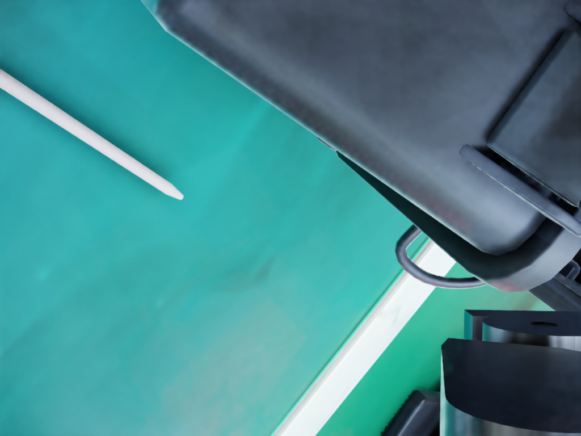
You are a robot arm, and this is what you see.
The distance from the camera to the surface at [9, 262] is 19.5 cm.
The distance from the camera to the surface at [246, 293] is 28.0 cm.
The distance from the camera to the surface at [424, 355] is 47.1 cm.
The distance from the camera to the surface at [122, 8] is 17.2 cm.
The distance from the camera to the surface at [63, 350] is 22.9 cm.
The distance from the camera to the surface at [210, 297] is 26.5 cm.
